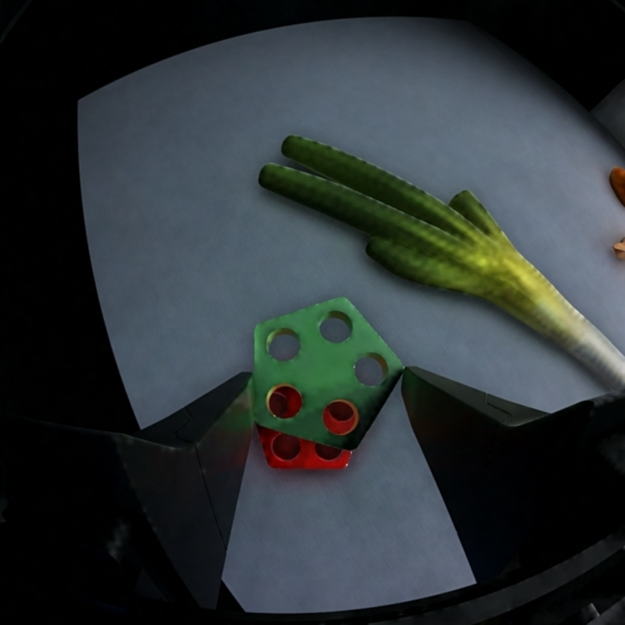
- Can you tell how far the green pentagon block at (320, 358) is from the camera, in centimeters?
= 10.8
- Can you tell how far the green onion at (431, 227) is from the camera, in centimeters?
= 15.4
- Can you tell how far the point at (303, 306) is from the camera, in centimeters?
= 16.1
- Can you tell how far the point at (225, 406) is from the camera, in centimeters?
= 7.3
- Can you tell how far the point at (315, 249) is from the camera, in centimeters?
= 17.3
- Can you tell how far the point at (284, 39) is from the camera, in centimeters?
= 27.0
